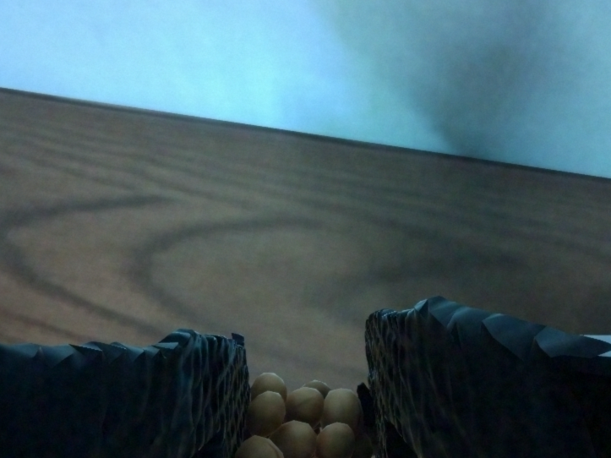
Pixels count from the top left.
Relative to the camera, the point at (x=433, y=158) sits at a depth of 24.7 centimetres.
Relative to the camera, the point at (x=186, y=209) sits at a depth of 23.4 centimetres.
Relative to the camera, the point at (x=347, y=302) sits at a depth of 20.5 centimetres.
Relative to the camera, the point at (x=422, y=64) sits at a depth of 19.6 centimetres.
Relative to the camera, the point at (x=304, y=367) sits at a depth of 19.1 centimetres.
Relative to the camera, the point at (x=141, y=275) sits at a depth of 21.5 centimetres.
